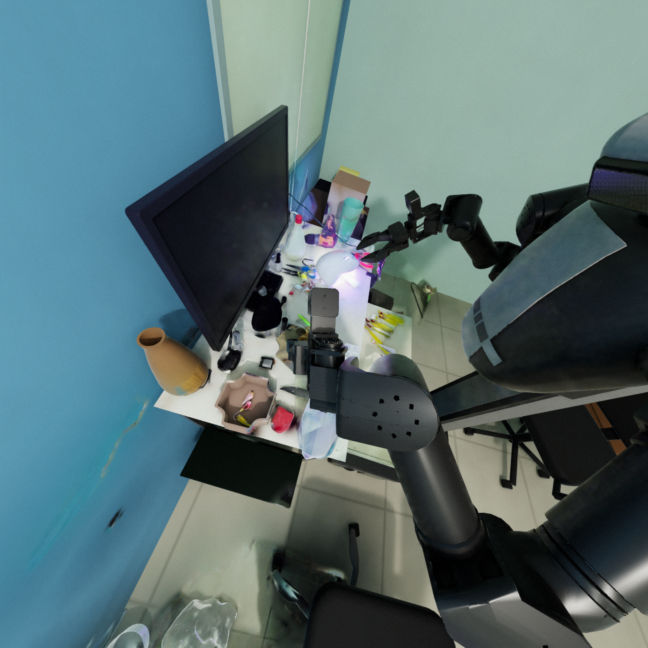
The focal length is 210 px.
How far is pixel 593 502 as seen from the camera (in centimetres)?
24.1

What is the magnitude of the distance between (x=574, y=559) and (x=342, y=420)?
11.56 inches

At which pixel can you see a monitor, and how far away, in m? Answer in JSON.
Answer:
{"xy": [217, 212], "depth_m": 0.412}

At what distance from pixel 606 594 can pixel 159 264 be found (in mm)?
649

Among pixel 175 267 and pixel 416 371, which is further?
pixel 175 267

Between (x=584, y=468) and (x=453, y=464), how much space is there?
1.506 meters

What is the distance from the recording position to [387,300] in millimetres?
1704

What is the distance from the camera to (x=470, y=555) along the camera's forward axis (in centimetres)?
23.4

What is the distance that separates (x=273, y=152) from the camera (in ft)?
1.944

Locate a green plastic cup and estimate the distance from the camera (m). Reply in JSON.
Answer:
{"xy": [351, 215], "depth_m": 0.935}

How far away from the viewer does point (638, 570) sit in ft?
0.673

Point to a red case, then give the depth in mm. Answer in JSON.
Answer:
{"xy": [280, 415], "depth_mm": 560}

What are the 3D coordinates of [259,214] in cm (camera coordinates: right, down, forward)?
(-18.0, -30.7, 60.4)

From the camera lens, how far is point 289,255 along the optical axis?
0.903 m

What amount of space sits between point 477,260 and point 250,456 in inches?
42.27

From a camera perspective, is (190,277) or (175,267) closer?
(175,267)

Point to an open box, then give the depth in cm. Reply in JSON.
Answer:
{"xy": [232, 405], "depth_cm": 56.8}

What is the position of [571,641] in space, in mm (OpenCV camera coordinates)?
(220, 282, 191)

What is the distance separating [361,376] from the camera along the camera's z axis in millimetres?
219

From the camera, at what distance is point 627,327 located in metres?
0.277

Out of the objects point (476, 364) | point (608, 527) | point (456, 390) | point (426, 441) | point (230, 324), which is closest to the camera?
point (426, 441)

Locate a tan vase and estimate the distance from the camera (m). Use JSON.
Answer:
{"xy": [172, 377], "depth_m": 0.466}
